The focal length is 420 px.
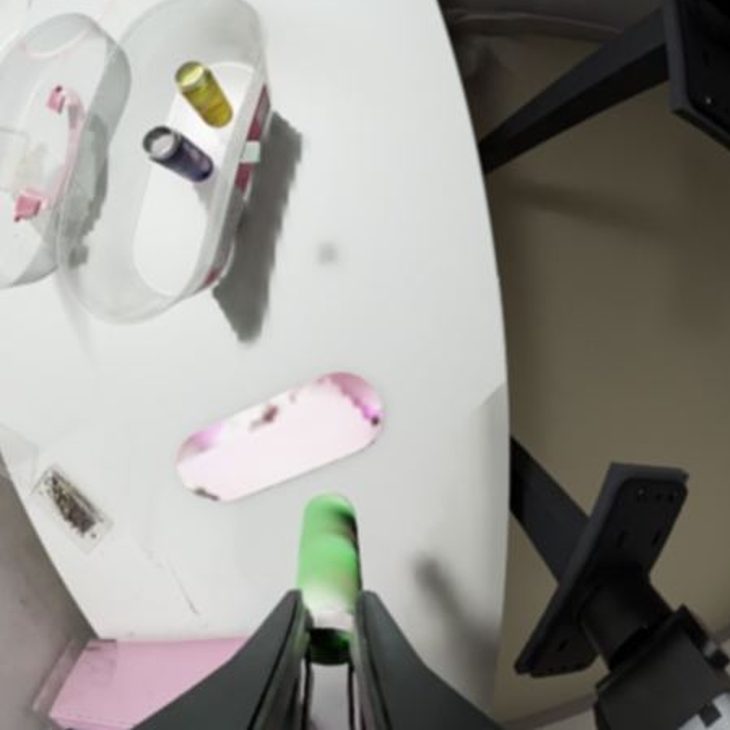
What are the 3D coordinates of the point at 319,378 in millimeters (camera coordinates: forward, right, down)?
(228, -25, 7)

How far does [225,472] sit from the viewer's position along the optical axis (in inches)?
9.31

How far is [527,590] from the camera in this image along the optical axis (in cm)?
125.7

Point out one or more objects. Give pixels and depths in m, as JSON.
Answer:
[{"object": "pink oval slab", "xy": [340, 410], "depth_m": 0.233}, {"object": "clear square container lid", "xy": [18, 451], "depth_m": 0.224}]

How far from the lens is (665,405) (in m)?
1.13

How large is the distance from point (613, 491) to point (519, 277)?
0.86 metres

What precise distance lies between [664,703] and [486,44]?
1.27m

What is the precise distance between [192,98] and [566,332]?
1.10 metres

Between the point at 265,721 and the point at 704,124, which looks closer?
the point at 265,721

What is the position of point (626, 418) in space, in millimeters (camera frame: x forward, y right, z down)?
(1131, 810, 146)

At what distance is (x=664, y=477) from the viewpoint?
249mm

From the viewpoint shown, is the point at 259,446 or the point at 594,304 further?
the point at 594,304

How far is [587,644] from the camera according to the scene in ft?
0.89

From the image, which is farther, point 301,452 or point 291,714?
point 301,452

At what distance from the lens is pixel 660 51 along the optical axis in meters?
0.22

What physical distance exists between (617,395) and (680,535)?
0.79 meters

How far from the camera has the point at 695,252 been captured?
1.03 metres

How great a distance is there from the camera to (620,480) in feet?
0.81
